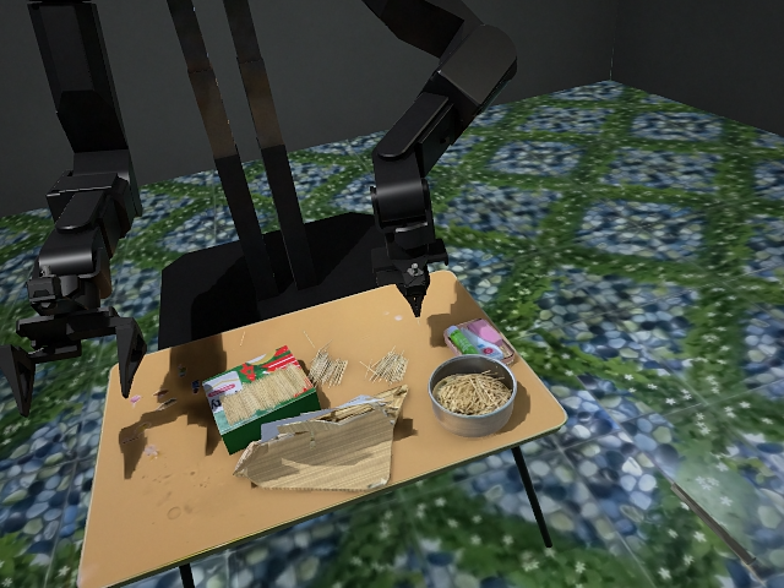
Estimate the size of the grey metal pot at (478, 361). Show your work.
Physical size: about 11.1 cm
Opposite edges: (428, 395), (515, 395)
Size in the image = 515 - 428 = 87 px
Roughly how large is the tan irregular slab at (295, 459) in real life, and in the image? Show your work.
Physical size: about 21.1 cm
Opposite edges: (233, 475), (392, 436)
Size in the image = sqrt((392 - 233)^2 + (475 - 436)^2) = 164 px
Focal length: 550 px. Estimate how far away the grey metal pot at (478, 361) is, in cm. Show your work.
Distance = focal length * physical size / size in the image = 550 * 11.1 / 87 = 70.2 cm
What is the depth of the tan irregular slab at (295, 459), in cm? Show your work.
Distance = focal length * physical size / size in the image = 550 * 21.1 / 164 = 70.8 cm
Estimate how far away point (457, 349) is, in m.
0.847
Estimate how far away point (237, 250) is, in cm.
151.4
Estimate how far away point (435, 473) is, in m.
0.689
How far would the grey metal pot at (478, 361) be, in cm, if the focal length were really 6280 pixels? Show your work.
Distance = focal length * physical size / size in the image = 6280 * 11.1 / 87 = 801.2 cm
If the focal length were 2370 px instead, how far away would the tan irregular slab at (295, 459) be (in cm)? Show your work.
Distance = focal length * physical size / size in the image = 2370 * 21.1 / 164 = 304.9 cm
